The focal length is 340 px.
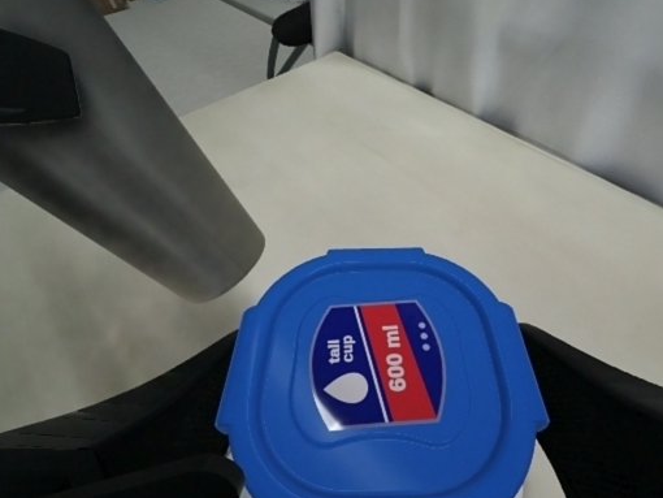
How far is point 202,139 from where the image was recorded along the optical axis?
1.729ft

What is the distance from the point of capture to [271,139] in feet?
1.675

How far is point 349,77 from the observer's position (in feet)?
1.990

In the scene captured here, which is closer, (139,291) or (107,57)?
(107,57)

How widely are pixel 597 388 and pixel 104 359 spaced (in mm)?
371

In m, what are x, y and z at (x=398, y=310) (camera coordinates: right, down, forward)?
(0.022, 0.019, 0.102)

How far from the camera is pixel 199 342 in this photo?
0.320 metres

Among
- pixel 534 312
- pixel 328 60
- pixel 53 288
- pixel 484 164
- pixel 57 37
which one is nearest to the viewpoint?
pixel 57 37

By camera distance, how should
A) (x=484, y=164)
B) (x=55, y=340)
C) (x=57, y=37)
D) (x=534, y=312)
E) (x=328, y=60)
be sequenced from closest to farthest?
1. (x=57, y=37)
2. (x=534, y=312)
3. (x=55, y=340)
4. (x=484, y=164)
5. (x=328, y=60)

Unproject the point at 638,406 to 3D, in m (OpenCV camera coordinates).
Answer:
(0.059, 0.030, 0.057)

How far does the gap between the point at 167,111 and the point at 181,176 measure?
3.2cm

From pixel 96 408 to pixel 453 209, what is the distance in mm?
376

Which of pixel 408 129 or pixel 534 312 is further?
pixel 408 129

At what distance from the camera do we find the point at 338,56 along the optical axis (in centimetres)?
66.0

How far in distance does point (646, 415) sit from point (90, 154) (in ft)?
0.624

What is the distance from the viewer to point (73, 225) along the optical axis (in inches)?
6.59

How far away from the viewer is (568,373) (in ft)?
0.255

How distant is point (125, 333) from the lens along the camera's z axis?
33.6 cm

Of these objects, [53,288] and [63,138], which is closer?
[63,138]

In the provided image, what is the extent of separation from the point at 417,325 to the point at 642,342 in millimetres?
305

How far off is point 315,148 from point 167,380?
43.6 cm

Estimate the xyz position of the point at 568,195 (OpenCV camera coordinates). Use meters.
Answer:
(0.288, -0.064, 0.380)

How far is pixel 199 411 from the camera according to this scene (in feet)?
0.287
